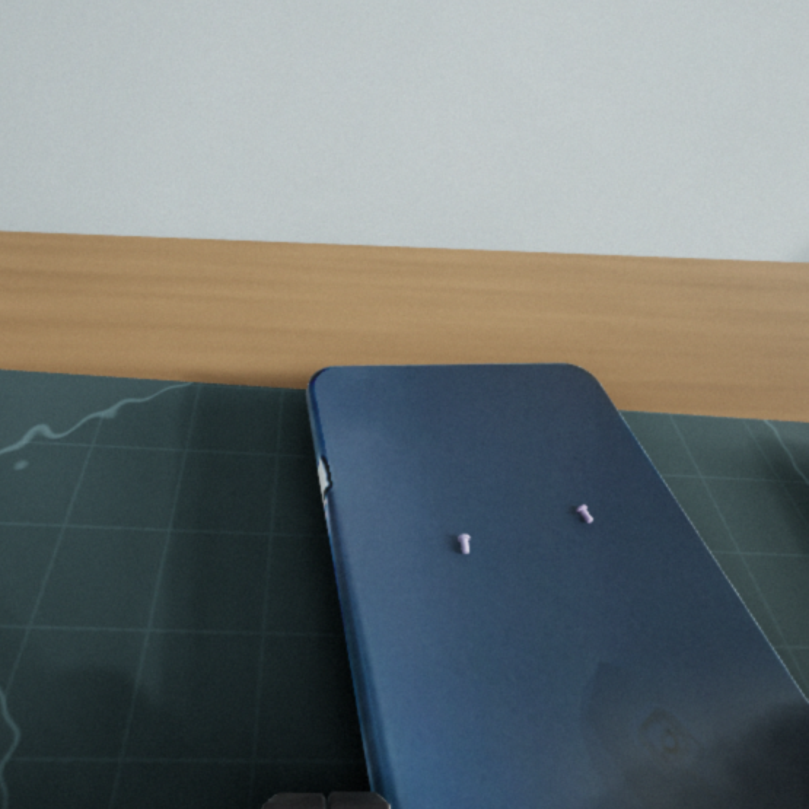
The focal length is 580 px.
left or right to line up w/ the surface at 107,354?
From what I can see, left.
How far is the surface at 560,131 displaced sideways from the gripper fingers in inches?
4.2 inches right, approximately.
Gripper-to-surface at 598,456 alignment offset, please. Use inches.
About 2.4 inches right and 1.4 inches up.
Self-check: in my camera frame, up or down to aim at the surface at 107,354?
Up from the camera's view.
